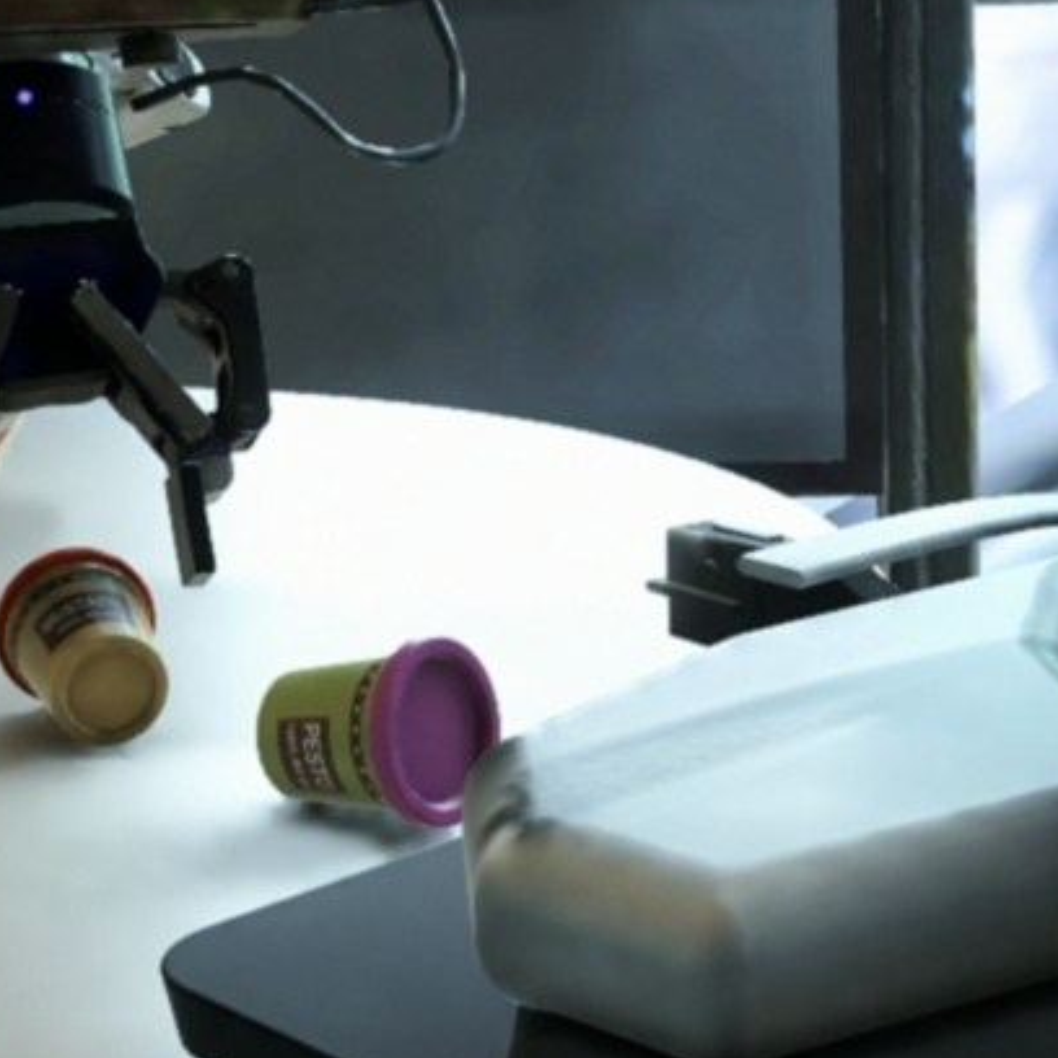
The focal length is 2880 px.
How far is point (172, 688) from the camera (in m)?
0.945
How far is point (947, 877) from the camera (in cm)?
34.9
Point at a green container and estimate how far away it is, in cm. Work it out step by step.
Pixel: (302, 750)
Opposite edges: (322, 666), (324, 803)
Size in pixels = sqrt((324 - 322)^2 + (803 - 666)^2) = 137 px
True size: about 3.8 cm
Distance = focal length * true size / size in pixels = 2880 * 3.8 / 137 = 79.9 cm
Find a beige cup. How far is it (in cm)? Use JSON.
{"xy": [94, 615], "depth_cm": 88.2}
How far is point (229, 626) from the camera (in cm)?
101.9
